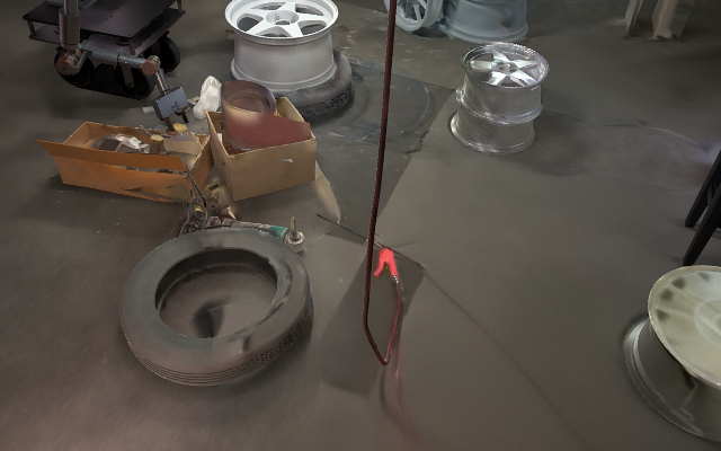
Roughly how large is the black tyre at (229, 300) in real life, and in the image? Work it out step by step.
Real size ≈ 58.3 cm
Edges: (125, 335), (308, 274)
Size in pixels = √((308 − 125)² + (335 − 274)²) = 193 px
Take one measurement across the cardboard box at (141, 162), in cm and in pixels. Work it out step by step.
Real size ≈ 60.4 cm
Edges: (47, 153), (210, 170)
Size in pixels = √((210 − 47)² + (170 − 153)²) = 164 px
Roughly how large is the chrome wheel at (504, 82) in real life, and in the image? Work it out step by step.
Real size ≈ 31.8 cm
Edges: (464, 80), (540, 85)
Size in pixels = √((540 − 464)² + (85 − 80)²) = 76 px
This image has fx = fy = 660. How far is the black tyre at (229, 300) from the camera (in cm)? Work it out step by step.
Depth = focal length × real size / size in pixels = 660 × 58.3 / 193 = 199.4 cm
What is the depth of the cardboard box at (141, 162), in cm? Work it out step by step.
Depth = focal length × real size / size in pixels = 660 × 60.4 / 164 = 243.1 cm
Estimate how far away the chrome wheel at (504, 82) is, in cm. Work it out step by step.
Depth = focal length × real size / size in pixels = 660 × 31.8 / 76 = 276.2 cm
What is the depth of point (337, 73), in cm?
301.6
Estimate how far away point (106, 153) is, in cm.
238.6
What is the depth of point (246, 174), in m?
2.51
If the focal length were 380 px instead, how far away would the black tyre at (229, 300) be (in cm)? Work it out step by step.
Depth = focal length × real size / size in pixels = 380 × 58.3 / 193 = 114.8 cm
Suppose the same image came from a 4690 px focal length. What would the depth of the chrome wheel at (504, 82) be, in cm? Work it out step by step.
Depth = focal length × real size / size in pixels = 4690 × 31.8 / 76 = 1962.4 cm
